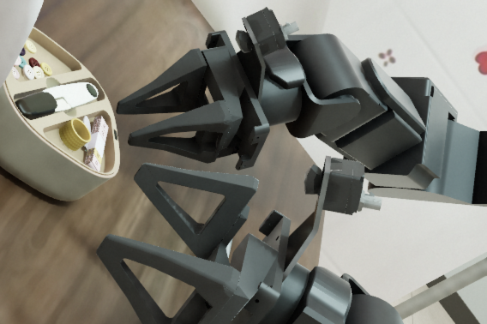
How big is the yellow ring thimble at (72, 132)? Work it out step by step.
Actual size ≈ 1.9 cm
Opposite edges: (66, 123), (83, 145)
Size in the image = √((83 − 66)² + (145 − 123)²) = 28 px
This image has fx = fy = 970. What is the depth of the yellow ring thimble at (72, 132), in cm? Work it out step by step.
Depth = focal length × actual size / size in the image = 970 × 1.9 / 28 = 65.8 cm
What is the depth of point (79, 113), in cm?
69.2
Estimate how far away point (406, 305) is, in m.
1.378
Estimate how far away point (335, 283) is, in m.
0.601
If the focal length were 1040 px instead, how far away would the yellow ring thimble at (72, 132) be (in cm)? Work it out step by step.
Depth = focal length × actual size / size in the image = 1040 × 1.9 / 28 = 70.6 cm
